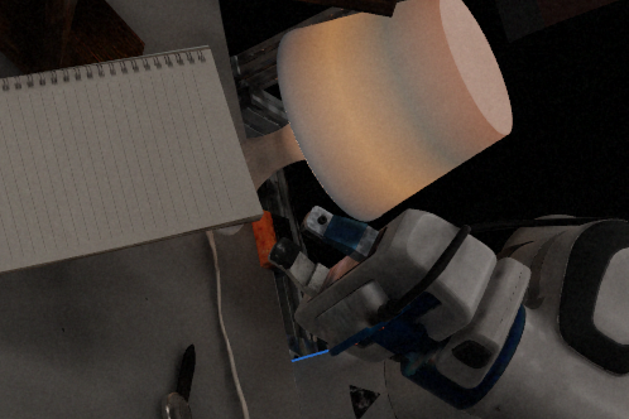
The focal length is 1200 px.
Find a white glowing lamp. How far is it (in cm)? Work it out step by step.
Pixel: (409, 104)
Endpoints: (340, 17), (401, 201)
Size in the image = sqrt((401 - 340)**2 + (201 - 17)**2) = 194 px
True size ~ 17.3 cm
Depth = focal length * true size / size in the image = 1200 * 17.3 / 194 = 107.0 cm
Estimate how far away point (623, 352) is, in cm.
82.1
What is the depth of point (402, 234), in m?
0.761
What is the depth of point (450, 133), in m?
1.015
